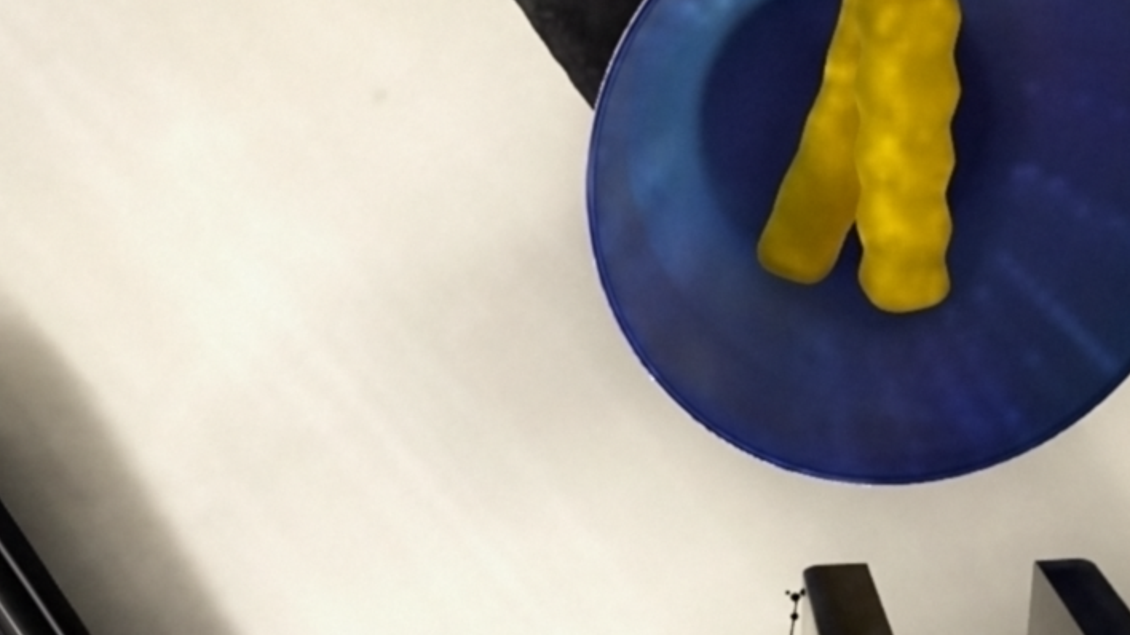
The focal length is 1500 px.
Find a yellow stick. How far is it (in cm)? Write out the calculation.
Pixel: (913, 3)
Edge pixels: (857, 138), (950, 138)
Size in pixels = 950 - 857 = 93 px
True size: about 1.4 cm
Depth = focal length * true size / size in pixels = 1500 * 1.4 / 93 = 22.6 cm
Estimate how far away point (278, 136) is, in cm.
26.8
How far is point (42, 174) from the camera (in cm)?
27.2
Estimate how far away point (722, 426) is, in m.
0.199
